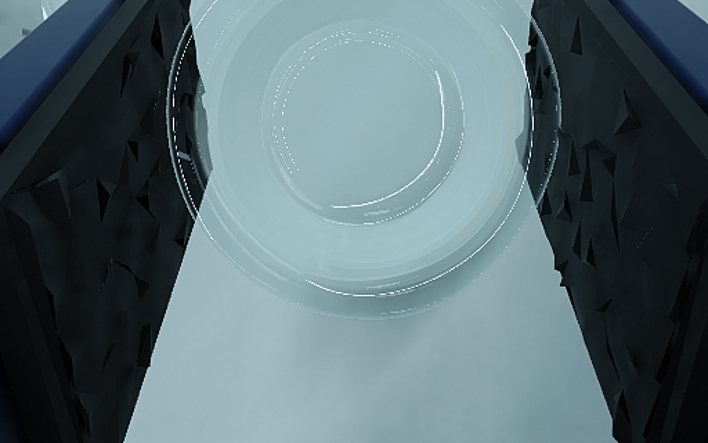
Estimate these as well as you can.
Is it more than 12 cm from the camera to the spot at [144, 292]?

No

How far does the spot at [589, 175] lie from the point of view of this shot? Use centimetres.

Roughly 6.5 cm from the viewpoint.

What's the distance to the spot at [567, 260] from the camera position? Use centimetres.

7.3 cm or so.

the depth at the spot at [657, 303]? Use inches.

About 1.9 in.

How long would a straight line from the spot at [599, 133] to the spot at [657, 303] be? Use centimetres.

About 1.6 cm.

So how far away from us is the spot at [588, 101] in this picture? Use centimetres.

The depth is 6.3 cm.

